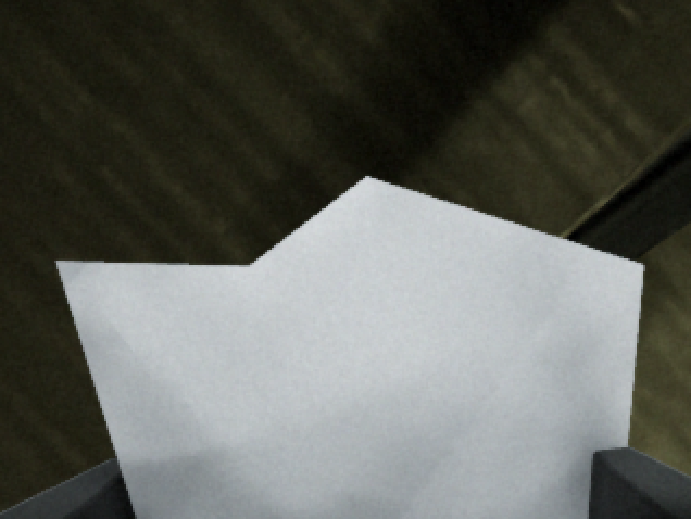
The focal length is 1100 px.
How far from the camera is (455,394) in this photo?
3.26 inches

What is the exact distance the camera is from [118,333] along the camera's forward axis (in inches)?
3.39

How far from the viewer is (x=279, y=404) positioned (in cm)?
8.4

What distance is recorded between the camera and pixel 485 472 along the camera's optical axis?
0.085 metres

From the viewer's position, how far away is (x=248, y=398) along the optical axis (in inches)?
3.31

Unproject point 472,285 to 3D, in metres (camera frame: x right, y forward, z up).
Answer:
(0.010, 0.086, -0.002)

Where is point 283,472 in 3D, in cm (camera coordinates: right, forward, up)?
(-0.5, 8.1, -1.6)

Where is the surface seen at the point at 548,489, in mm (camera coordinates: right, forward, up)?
(17, 88, -19)

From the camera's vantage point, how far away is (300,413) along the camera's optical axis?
83 mm

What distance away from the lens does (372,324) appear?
3.35 inches

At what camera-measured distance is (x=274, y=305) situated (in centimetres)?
8.8

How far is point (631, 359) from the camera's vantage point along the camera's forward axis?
8.8 cm
